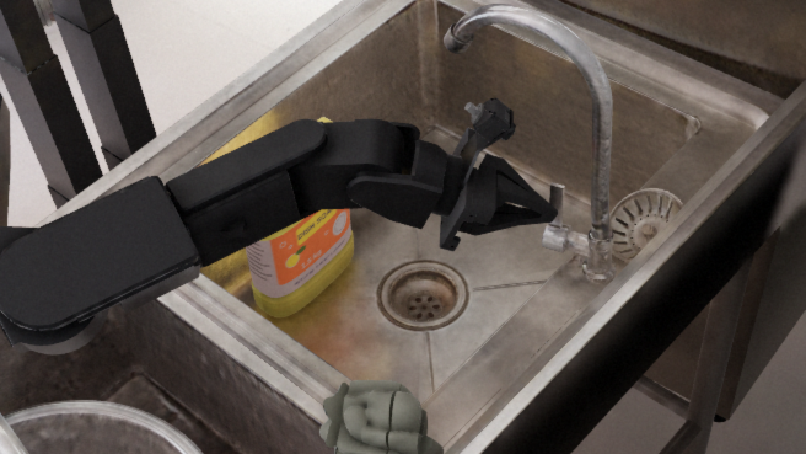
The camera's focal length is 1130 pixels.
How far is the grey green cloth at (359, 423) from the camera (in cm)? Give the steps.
Physical span ≈ 9.2 cm
Endpoints: (323, 423), (427, 423)
Span in the image = 427 - 323 = 104 px
Distance = focal length * physical span / span in the image = 1130 * 9.2 / 104 = 100.0 cm
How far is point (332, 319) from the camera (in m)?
1.389
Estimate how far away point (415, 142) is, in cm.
101.1
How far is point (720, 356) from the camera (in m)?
1.513
